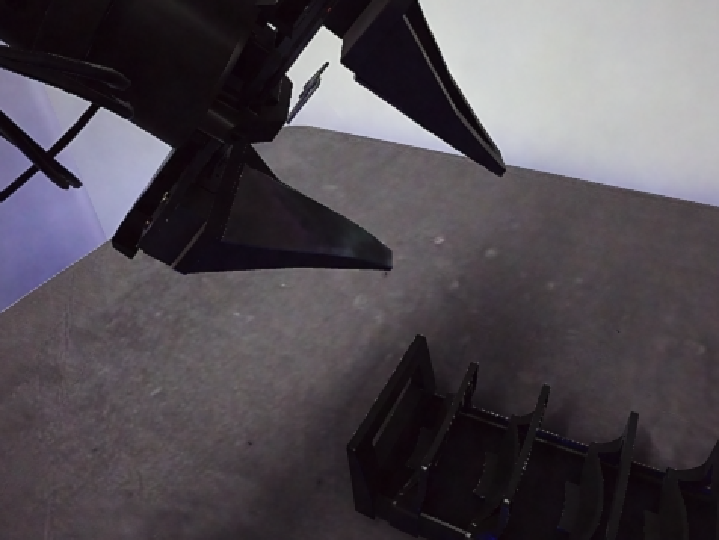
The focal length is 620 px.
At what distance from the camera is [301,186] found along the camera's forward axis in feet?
2.779

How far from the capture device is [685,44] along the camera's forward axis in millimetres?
649

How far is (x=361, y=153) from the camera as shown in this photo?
90.7 centimetres

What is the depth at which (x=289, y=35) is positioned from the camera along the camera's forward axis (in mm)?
185

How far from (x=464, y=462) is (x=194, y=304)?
0.340 m

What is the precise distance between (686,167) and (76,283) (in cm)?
73.1

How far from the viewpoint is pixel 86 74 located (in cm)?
14.6

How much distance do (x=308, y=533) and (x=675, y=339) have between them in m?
0.371

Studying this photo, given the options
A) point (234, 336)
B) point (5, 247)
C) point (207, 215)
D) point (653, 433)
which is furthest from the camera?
point (5, 247)

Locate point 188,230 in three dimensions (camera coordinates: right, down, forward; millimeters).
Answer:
(-60, -14, 217)

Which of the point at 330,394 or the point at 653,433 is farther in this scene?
the point at 330,394

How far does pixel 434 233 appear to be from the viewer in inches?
28.91

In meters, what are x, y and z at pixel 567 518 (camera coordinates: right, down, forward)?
(0.145, 0.173, 0.436)

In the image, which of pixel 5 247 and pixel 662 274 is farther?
pixel 5 247

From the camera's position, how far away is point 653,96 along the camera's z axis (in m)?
0.698

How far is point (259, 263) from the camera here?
22.8 centimetres

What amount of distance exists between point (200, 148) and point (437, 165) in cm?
67.5

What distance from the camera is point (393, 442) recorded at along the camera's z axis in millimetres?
470

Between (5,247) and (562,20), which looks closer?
(562,20)

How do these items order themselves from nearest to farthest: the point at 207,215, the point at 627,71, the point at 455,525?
the point at 207,215
the point at 455,525
the point at 627,71

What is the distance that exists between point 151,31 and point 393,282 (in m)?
0.520

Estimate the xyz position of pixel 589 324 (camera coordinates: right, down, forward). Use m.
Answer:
(0.223, 0.052, 0.595)

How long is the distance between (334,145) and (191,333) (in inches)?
16.16
